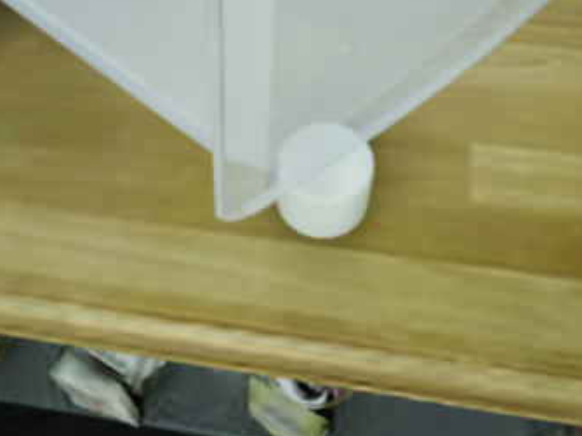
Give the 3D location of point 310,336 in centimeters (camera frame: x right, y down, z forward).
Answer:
(0.6, 4.1, 24.3)

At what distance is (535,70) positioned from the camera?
302 mm

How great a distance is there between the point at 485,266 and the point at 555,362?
4.0 cm

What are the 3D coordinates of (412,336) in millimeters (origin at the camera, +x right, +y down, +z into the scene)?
(41, 41, 244)

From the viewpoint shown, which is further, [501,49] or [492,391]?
[501,49]

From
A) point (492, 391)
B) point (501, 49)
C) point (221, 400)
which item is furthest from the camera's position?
point (221, 400)

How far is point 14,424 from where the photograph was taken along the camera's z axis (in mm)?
966

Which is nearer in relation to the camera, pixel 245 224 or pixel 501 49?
pixel 245 224

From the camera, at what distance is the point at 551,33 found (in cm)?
31.3

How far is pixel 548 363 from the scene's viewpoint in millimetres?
240

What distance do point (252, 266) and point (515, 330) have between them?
93 millimetres

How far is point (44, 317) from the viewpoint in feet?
0.82

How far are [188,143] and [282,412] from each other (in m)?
0.53

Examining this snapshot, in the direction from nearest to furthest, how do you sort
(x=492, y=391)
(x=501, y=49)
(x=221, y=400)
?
(x=492, y=391) < (x=501, y=49) < (x=221, y=400)

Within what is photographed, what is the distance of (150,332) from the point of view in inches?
9.73

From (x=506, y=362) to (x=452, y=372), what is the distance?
0.02 meters

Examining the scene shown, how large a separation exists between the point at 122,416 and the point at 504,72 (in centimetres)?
63.2

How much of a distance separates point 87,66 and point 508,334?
0.20 m

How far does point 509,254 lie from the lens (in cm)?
26.0

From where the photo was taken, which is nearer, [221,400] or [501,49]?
[501,49]

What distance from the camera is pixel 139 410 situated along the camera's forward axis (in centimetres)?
82.7

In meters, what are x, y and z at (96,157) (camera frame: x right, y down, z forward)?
(-0.078, -0.024, 0.279)

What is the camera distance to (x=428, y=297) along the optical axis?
251mm
